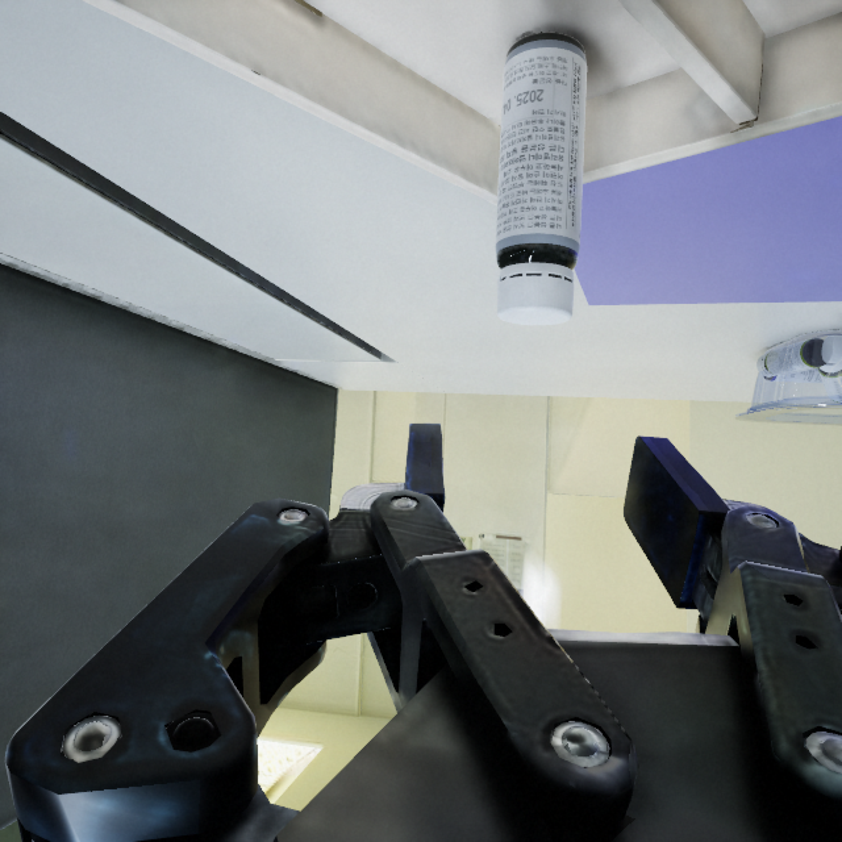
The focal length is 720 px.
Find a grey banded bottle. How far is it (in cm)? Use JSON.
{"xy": [547, 123], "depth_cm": 19.3}
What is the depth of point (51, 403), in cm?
54.5
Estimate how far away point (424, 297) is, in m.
0.522
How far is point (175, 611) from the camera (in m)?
0.092
